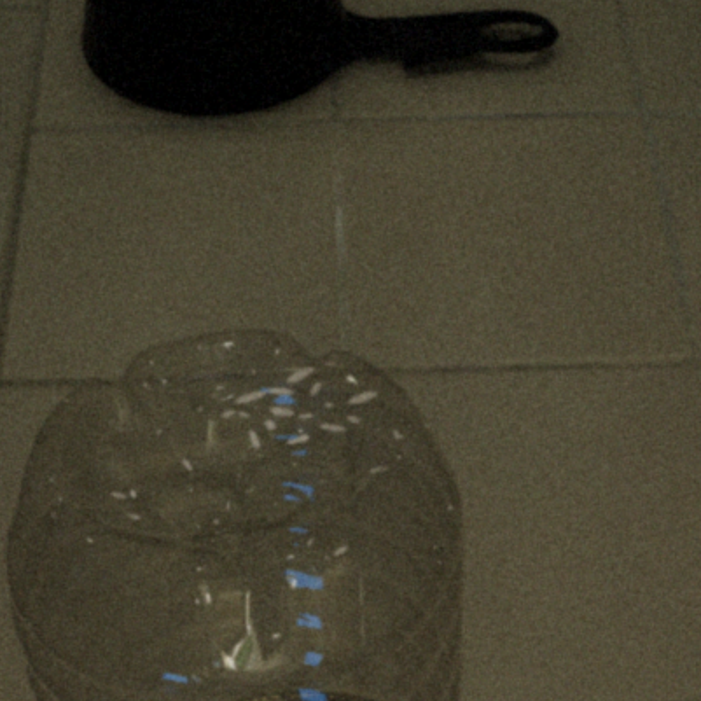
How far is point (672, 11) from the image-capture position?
20.22 inches

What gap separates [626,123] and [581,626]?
19.7 cm

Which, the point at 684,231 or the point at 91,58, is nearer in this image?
the point at 684,231

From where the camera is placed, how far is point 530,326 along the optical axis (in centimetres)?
42.7

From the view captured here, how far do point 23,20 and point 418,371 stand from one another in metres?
0.220

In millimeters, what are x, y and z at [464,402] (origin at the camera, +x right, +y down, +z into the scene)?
(35, 16, 409)

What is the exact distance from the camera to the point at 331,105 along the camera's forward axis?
485 millimetres

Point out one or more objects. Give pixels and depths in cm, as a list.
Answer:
- black pot (189, 4): 44.9 cm
- clear plastic bottle (306, 532): 15.6 cm

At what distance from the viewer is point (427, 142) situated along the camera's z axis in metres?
0.473

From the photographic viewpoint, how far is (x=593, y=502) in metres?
0.389

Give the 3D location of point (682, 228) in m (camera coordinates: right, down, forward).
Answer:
(0.112, -0.041, 0.451)

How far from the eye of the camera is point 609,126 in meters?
0.478

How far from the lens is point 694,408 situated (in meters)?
0.408

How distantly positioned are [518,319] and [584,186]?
0.207 ft

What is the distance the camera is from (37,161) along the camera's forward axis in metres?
0.469

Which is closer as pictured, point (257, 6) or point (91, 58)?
point (257, 6)

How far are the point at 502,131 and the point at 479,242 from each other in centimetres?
5.2

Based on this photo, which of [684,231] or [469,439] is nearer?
[469,439]
